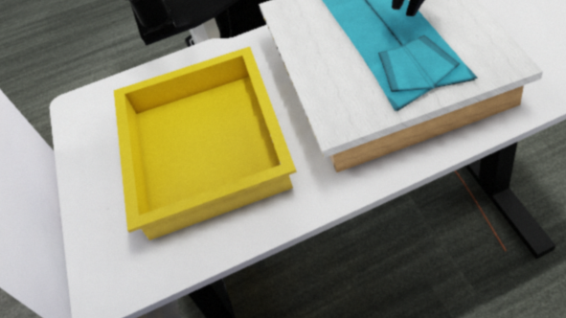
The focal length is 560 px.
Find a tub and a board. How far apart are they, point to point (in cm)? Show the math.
Tub: pixel (174, 170), depth ≈ 111.0 cm
Board: pixel (337, 78), depth ≈ 108.4 cm
Offset across the image ≈ 36.8 cm
Depth offset = 111.0 - 108.4 = 2.6 cm
Straight-line distance = sqrt(offset across the image^2 + depth offset^2) = sqrt(36.8^2 + 2.6^2) = 36.9 cm
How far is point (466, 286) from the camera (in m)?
1.641
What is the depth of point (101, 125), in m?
1.222
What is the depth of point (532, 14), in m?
1.292
